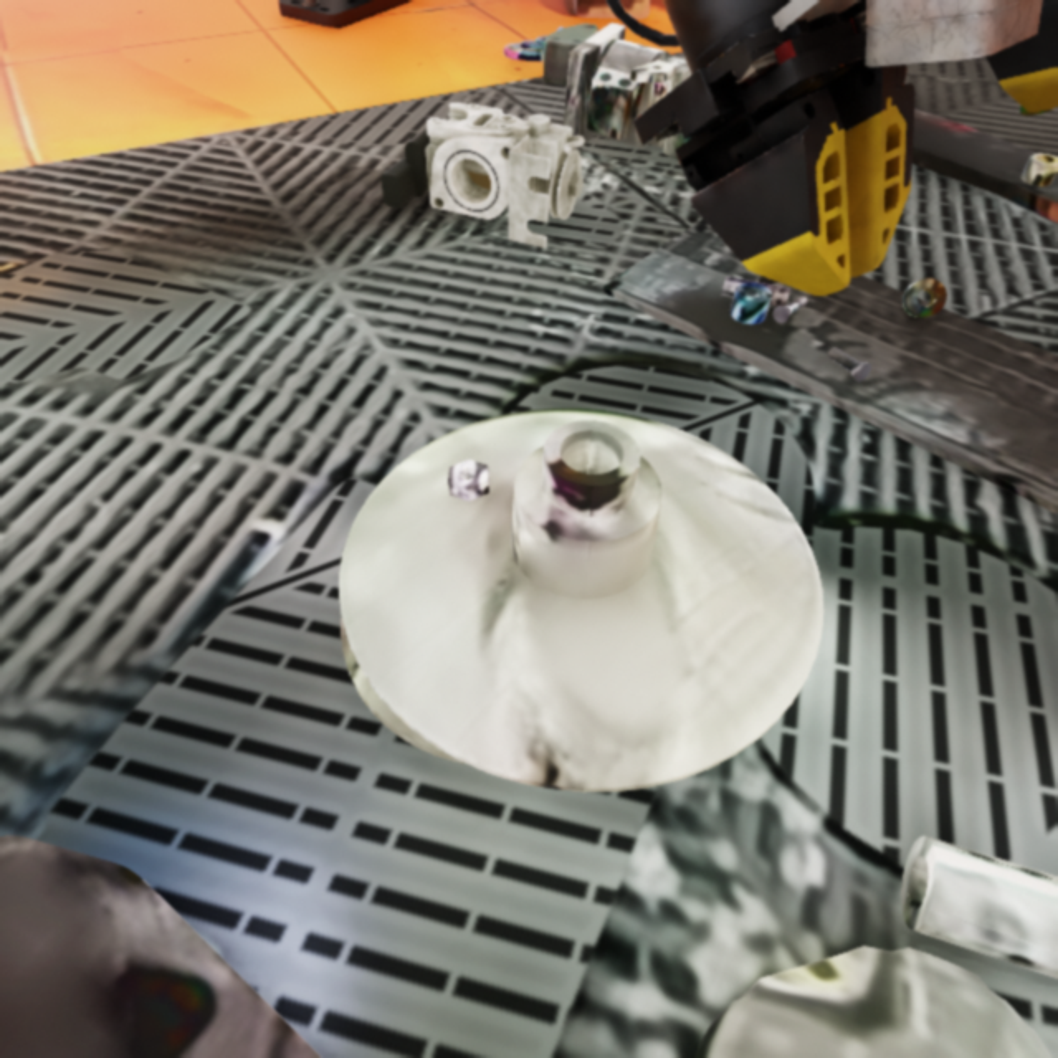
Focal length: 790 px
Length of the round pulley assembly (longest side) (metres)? 0.132 m
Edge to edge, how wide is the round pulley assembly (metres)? 0.094 m
